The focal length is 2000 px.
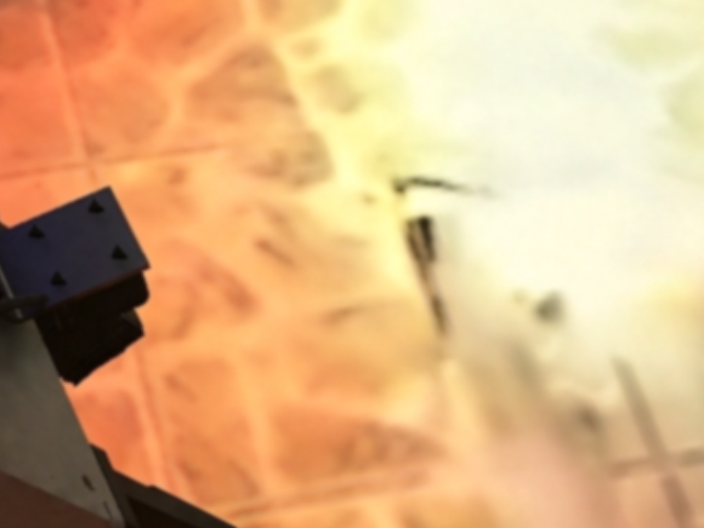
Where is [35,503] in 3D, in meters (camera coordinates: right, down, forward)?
(-0.069, 0.052, 0.432)

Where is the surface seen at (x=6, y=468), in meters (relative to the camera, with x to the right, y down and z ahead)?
(-0.073, 0.043, 0.420)

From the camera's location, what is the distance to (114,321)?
581 millimetres

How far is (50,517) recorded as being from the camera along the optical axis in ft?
1.442

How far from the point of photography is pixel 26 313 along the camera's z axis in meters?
0.478

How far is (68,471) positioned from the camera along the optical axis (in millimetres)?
449

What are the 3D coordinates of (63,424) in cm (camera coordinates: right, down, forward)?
(-6.8, 3.7, 46.5)

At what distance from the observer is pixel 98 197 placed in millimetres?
496

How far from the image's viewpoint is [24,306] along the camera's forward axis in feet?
1.553

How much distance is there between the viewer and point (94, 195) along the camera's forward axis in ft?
1.630

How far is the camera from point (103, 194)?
0.497 metres

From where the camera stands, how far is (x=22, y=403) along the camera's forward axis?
0.452m
